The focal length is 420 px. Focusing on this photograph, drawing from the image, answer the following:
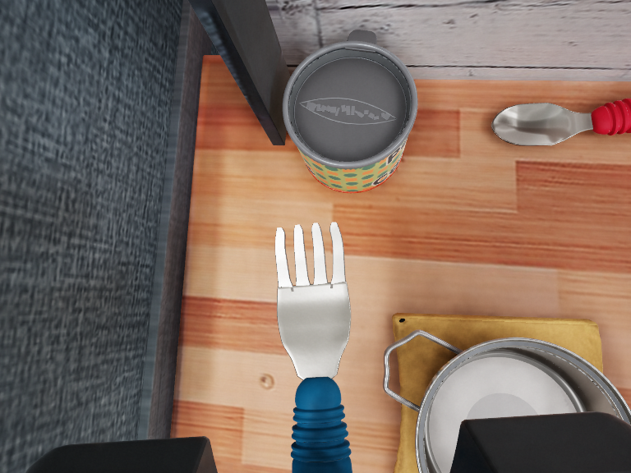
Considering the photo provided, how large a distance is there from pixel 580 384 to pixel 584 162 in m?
0.128

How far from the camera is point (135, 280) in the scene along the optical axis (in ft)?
0.749

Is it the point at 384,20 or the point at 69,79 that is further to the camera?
the point at 384,20

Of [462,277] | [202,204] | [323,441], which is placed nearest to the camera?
[323,441]

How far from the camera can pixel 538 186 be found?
252 mm

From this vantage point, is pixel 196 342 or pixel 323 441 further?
pixel 196 342

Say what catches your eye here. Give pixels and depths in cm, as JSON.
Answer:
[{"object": "fork", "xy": [325, 303], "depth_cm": 15.1}, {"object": "utensil", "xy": [609, 121], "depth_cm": 23.9}]

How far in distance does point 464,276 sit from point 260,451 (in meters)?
0.159

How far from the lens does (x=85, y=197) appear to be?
0.186 m

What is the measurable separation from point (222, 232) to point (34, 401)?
0.451 feet

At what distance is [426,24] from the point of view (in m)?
0.218

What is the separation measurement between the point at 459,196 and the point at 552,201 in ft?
0.176

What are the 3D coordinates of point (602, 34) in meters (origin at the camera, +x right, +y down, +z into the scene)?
(0.148, -0.104, 0.216)

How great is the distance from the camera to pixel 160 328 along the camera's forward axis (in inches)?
9.64

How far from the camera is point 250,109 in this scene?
283 mm

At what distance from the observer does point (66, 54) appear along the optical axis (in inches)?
6.81

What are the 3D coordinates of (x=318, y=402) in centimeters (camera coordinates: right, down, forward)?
(0.1, 5.5, 13.8)

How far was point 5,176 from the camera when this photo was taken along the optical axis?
0.145m
